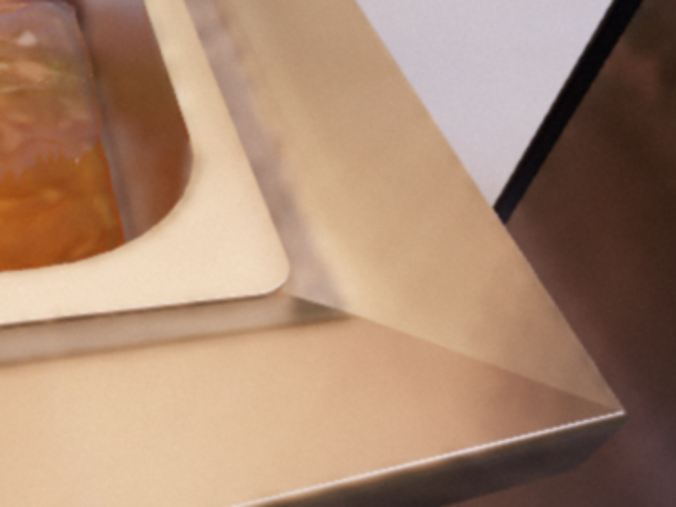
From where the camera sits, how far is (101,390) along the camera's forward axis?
139mm

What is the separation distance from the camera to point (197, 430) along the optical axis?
0.139 m

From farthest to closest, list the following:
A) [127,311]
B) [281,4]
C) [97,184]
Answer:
1. [97,184]
2. [281,4]
3. [127,311]

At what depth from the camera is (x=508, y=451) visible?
15.8 centimetres

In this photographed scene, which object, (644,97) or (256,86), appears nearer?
(256,86)

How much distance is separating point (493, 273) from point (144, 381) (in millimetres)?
95

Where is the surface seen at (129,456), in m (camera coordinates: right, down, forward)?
(-0.038, 0.037, 0.132)

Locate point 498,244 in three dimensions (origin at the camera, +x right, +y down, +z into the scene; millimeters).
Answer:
(45, -2, 200)

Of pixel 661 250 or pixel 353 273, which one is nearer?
pixel 353 273

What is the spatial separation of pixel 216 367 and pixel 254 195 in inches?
2.55

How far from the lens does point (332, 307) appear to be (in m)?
0.174

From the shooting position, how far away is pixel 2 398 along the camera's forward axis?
133 millimetres

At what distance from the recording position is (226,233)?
188 mm

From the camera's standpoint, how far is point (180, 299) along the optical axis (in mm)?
170

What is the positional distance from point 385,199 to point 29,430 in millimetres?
109

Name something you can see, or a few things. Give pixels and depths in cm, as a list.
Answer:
- steel tray [222, 233]: 18.8 cm

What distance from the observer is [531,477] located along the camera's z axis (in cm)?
18.1

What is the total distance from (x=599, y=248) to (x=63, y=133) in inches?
17.61
